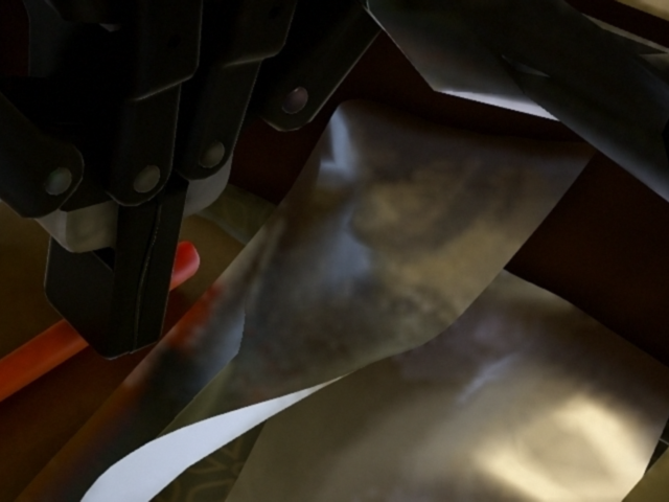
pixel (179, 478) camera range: 14.2 inches
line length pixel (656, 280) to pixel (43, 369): 4.6 inches
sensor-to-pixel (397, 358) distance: 15.0 inches
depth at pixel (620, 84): 4.7 inches
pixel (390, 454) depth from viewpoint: 14.1 inches
